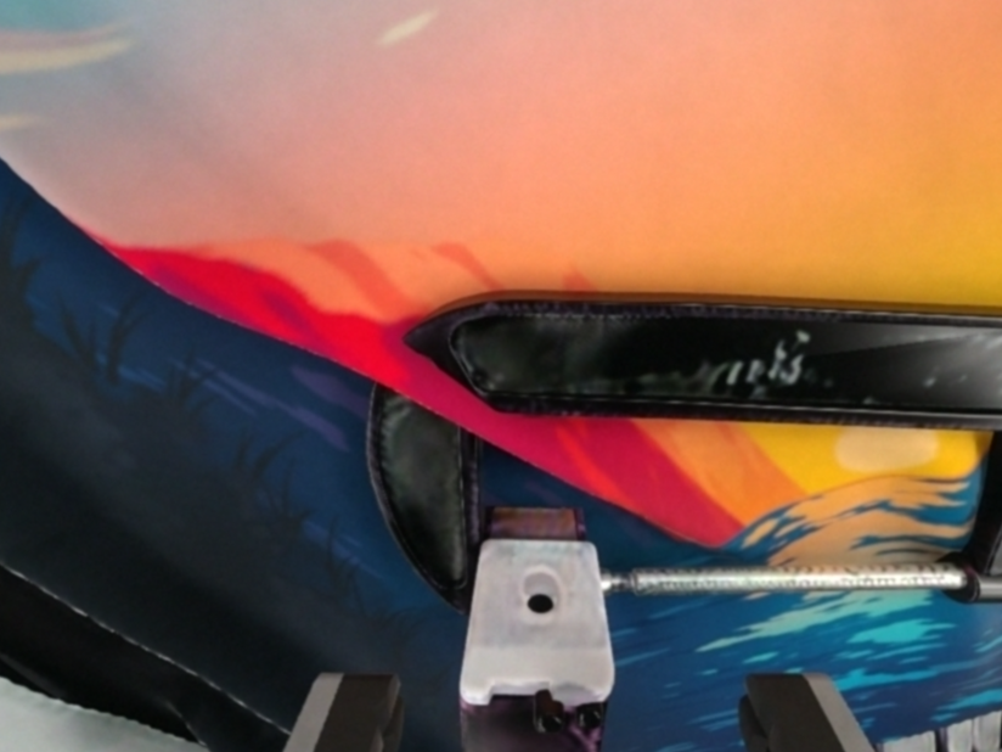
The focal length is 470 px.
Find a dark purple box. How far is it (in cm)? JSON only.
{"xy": [553, 685], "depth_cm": 13.3}
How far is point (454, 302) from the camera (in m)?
0.167
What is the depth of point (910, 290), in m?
0.176
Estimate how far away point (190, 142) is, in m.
0.147
